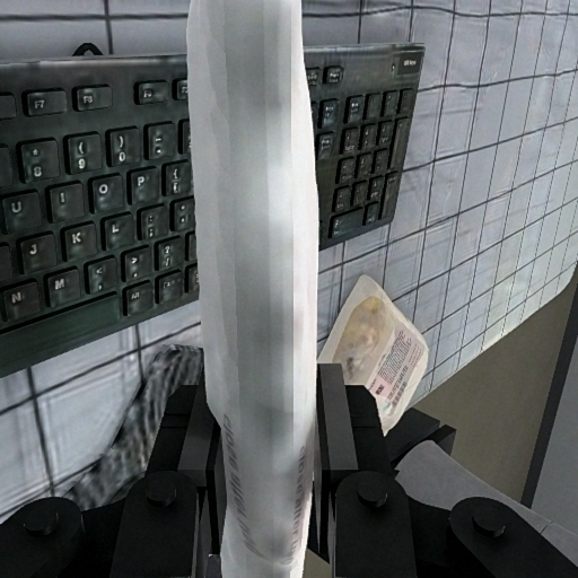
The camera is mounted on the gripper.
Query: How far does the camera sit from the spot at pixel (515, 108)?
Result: Approximately 0.591 metres.
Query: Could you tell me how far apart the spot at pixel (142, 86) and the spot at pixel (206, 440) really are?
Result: Approximately 0.184 metres.
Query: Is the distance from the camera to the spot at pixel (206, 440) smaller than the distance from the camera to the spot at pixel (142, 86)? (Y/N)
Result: Y.
